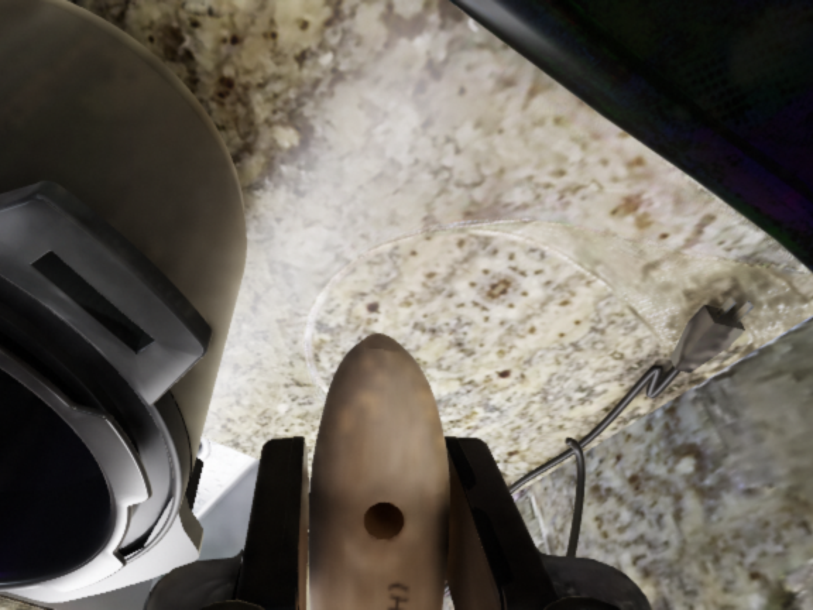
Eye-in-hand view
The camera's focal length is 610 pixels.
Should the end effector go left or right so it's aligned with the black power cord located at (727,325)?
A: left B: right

B

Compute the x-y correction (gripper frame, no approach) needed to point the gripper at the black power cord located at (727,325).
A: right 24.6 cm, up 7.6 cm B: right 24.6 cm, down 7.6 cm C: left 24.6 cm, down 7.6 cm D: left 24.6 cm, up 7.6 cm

B

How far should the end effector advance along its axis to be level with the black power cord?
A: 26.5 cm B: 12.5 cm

A

